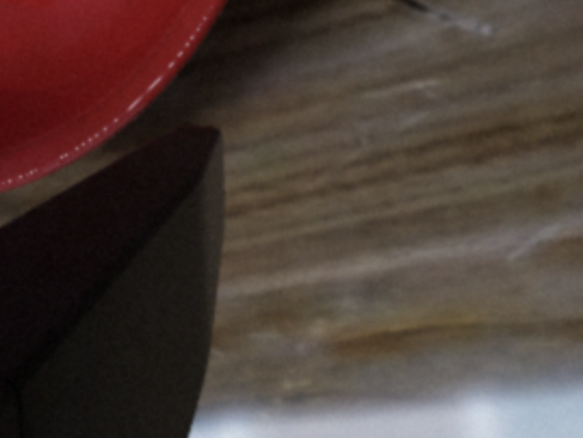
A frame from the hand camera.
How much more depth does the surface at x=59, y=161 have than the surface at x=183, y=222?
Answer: ~16.2 centimeters
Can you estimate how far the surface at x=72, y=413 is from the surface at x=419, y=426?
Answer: ~22.0 centimeters
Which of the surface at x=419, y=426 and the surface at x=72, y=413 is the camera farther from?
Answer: the surface at x=419, y=426
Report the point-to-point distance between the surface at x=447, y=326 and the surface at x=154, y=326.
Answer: ~20.1 centimeters
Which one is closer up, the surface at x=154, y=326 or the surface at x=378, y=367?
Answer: the surface at x=154, y=326
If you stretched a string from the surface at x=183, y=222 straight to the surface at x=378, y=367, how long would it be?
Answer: ~20.1 centimeters
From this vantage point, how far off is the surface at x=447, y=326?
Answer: ~28.1 centimeters
